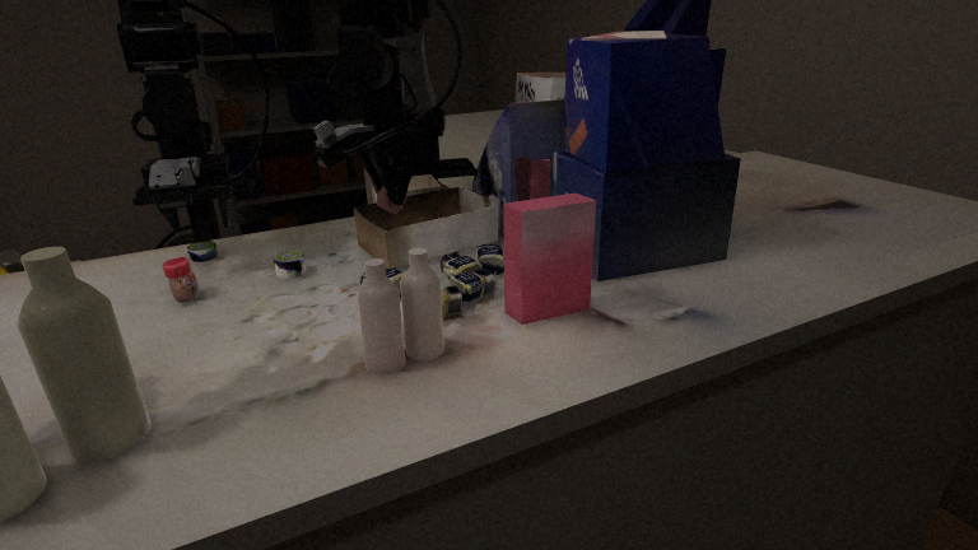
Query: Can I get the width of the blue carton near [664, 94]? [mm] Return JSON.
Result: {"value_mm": 184}
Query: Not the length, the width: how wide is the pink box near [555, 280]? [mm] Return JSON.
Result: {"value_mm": 102}
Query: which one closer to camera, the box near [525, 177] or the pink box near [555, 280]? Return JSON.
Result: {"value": "pink box"}
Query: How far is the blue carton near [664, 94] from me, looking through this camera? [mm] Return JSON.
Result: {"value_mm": 664}
